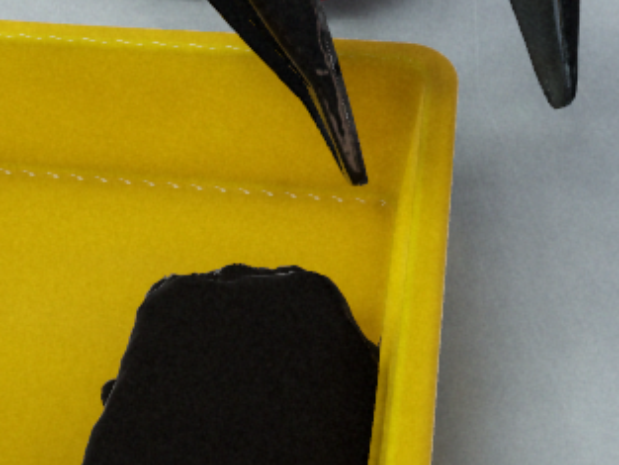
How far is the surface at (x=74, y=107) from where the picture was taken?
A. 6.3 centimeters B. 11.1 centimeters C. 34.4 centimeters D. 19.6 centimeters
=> C.
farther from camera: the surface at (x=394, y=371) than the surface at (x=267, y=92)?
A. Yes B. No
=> B.
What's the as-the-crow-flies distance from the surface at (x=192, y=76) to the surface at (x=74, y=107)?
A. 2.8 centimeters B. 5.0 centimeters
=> B.
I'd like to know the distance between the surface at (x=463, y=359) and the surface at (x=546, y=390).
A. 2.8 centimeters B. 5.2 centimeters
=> A.
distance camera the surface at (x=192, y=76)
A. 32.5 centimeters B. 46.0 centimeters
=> A.
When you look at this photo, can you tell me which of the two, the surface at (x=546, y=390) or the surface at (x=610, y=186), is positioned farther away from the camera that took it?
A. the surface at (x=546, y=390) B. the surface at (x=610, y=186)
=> B.
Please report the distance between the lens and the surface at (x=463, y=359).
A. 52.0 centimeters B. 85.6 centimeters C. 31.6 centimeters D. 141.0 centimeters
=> C.
